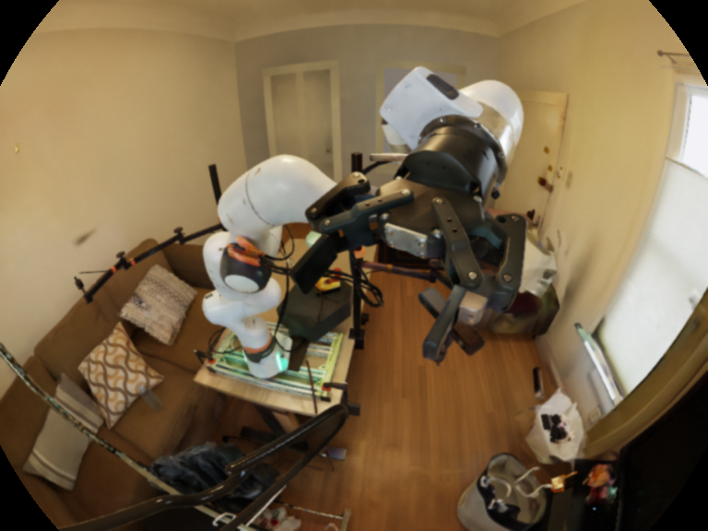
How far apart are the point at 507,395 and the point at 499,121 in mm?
1941

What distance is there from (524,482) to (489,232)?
1.435 m

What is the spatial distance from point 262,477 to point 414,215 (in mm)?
1207

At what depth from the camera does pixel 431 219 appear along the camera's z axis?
0.546 ft

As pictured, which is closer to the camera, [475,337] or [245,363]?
[475,337]

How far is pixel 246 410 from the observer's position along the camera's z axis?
1.519m

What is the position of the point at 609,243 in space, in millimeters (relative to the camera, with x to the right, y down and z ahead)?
(1501, -127, 1103)

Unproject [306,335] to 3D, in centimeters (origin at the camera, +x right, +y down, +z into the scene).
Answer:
(-19.0, 27.8, 105.9)

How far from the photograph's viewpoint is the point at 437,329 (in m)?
0.123

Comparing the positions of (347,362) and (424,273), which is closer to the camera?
(424,273)

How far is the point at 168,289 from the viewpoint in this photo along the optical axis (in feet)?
5.031

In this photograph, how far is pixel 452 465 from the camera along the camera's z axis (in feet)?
3.958

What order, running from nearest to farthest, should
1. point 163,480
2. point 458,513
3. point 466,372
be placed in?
point 163,480
point 458,513
point 466,372

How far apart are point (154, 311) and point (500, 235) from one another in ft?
5.994

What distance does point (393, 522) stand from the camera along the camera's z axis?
0.958m

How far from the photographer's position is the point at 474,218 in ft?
0.526

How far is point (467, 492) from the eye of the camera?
935 mm

